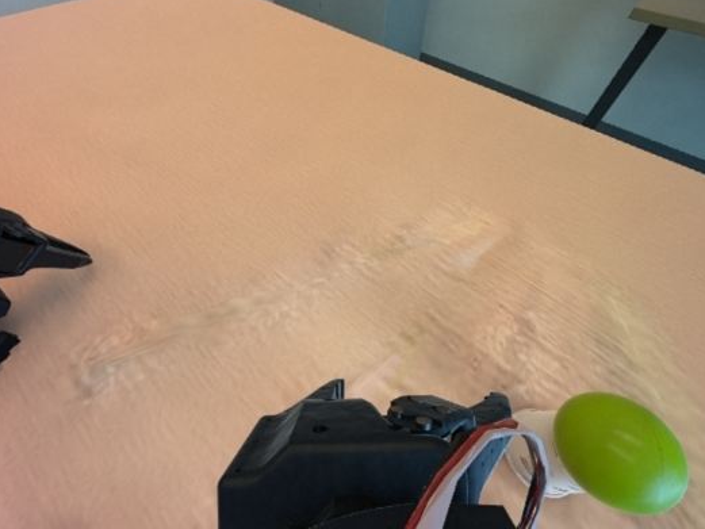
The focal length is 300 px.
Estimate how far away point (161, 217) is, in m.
0.384
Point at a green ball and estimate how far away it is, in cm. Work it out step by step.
Position in the image: (612, 444)
Opposite edges: (583, 490), (657, 416)
Size in the image = sqrt((657 - 583)**2 + (490 - 416)**2) = 105 px
Real size ~ 5.9 cm
Distance from the camera = focal length * real size / size in the image = 300 * 5.9 / 105 = 16.9 cm
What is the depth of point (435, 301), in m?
0.327
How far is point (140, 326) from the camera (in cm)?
30.3
